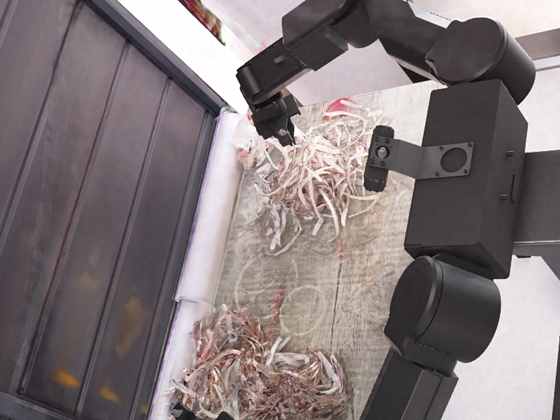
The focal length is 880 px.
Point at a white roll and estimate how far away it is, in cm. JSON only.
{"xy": [203, 285], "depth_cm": 205.6}
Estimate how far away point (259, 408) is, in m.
1.747
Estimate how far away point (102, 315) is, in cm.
189.0
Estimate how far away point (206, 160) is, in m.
2.240
